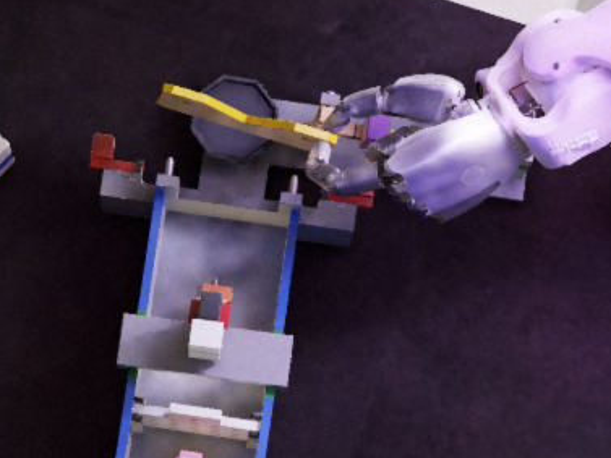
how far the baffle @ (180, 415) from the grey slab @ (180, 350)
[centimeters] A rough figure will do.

6 centimetres

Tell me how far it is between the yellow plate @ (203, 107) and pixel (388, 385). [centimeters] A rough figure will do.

34 centimetres

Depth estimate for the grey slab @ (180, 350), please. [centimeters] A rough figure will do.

250 centimetres

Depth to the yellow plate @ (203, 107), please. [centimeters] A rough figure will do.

245 centimetres

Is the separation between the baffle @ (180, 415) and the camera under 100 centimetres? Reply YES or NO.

NO

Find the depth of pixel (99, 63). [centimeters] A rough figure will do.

268 centimetres

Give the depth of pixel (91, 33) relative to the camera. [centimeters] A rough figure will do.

268 centimetres

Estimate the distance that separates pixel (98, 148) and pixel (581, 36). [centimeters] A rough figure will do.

47 centimetres

